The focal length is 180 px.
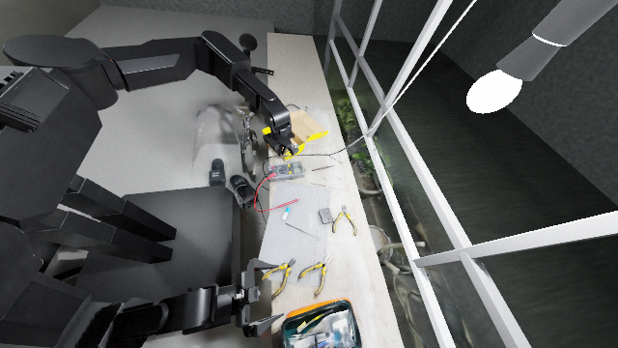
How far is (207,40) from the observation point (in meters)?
0.56

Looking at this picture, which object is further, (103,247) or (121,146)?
(121,146)

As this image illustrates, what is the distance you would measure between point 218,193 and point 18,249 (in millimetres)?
782

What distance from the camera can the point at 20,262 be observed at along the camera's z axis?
254mm

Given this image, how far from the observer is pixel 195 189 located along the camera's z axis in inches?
40.26

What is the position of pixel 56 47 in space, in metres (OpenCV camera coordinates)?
(-0.507, -0.253, 0.362)

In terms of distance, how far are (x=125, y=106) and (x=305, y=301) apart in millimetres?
2172

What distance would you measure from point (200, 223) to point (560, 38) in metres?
1.18

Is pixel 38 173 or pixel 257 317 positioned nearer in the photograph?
pixel 38 173

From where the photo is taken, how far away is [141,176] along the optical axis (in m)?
1.28

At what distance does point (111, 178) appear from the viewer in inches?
48.88

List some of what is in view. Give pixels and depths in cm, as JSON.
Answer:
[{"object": "grey work mat", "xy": [271, 251], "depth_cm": 61.7}, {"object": "bicycle", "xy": [246, 126], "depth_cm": 114.5}, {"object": "dark teal tool tray", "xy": [306, 316], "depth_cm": 53.0}, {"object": "grey multimeter", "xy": [284, 169], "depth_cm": 75.7}]

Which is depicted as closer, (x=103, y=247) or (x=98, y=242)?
(x=98, y=242)

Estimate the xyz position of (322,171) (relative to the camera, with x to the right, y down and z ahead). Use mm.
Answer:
(60, -11, 827)

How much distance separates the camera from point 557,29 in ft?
0.66

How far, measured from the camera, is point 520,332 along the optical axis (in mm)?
324

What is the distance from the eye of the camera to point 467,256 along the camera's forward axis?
39.8 cm

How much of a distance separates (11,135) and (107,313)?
0.39 metres
